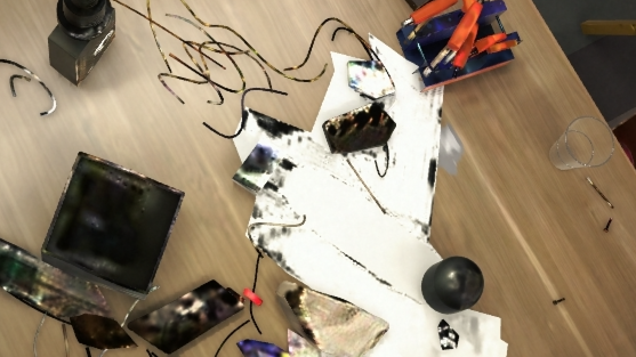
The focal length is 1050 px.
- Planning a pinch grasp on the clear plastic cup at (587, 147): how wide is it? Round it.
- I'd put it at 0.1m.
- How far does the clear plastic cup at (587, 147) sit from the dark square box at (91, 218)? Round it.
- roughly 0.9m
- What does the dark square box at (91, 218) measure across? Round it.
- Around 0.2m across.
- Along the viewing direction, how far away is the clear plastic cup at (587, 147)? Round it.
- The depth is 2.0m.
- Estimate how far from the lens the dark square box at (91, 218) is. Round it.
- 1.7m or so.
